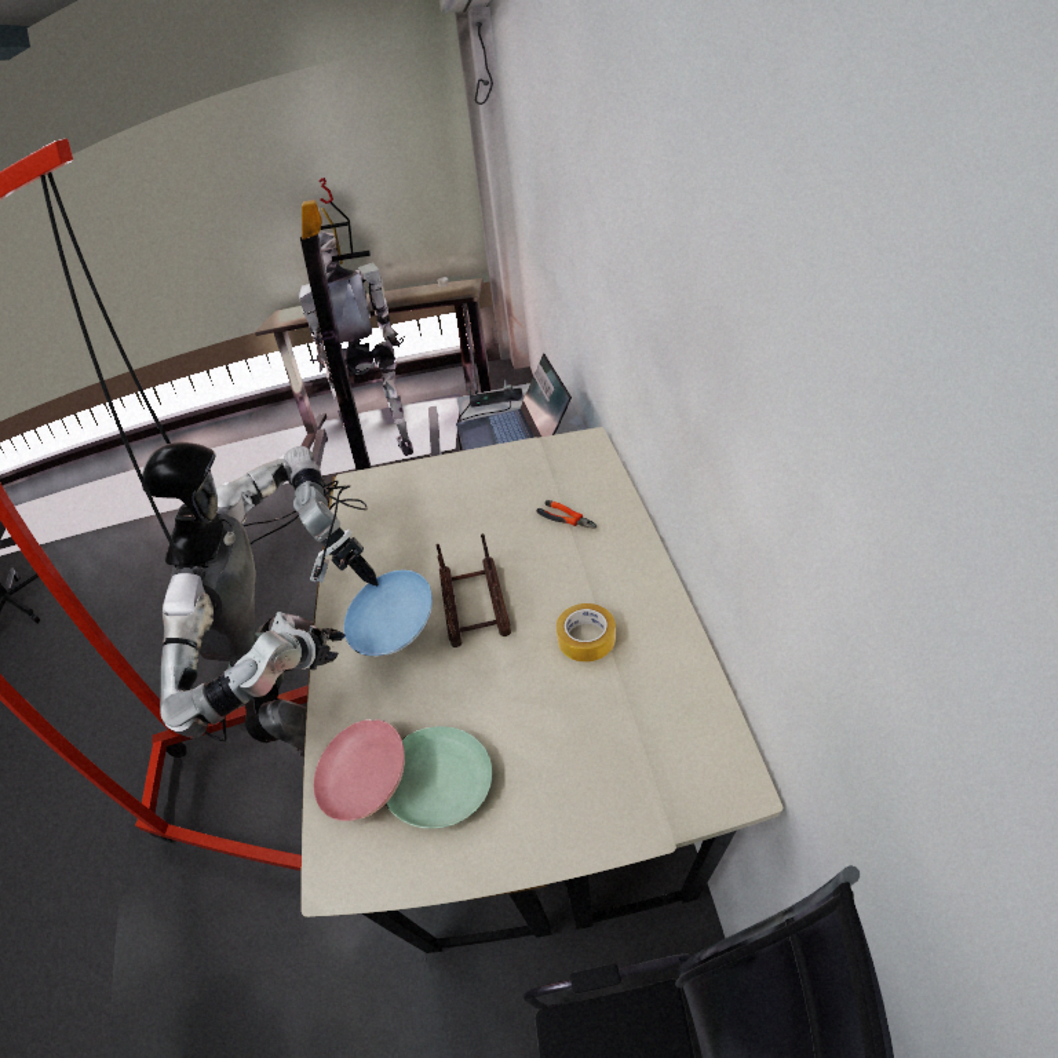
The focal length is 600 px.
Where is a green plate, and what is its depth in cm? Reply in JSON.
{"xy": [440, 765], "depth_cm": 96.2}
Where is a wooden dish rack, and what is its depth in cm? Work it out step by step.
Pixel: (504, 626)
Endpoints: (442, 597), (499, 583)
Span in pixels = sqrt((499 - 442)^2 + (597 - 583)^2) = 59 px
Physical span: about 11.3 cm
Depth = focal length * physical span / span in pixels = 600 * 11.3 / 59 = 114.9 cm
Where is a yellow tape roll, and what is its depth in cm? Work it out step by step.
Pixel: (577, 650)
Endpoints: (556, 633), (615, 633)
Span in pixels = 615 - 556 = 59 px
Physical span: about 11.0 cm
Depth = focal length * physical span / span in pixels = 600 * 11.0 / 59 = 111.9 cm
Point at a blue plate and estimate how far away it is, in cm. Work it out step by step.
Pixel: (385, 612)
Endpoints: (352, 650), (424, 578)
Span in pixels = sqrt((424 - 352)^2 + (650 - 578)^2) = 102 px
Physical span: about 19.3 cm
Depth = focal length * physical span / span in pixels = 600 * 19.3 / 102 = 113.5 cm
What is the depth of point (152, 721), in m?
1.926
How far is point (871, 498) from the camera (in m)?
0.548
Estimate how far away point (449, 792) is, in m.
0.922
